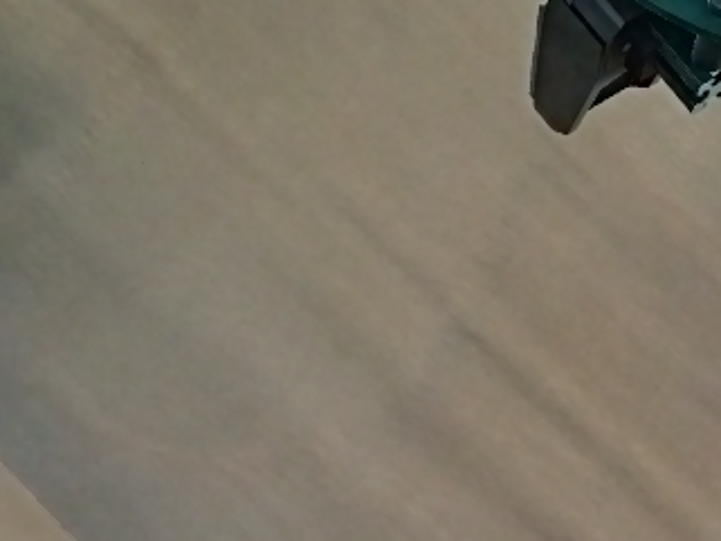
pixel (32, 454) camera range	916 mm
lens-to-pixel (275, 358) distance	923 mm
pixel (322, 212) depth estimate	936 mm
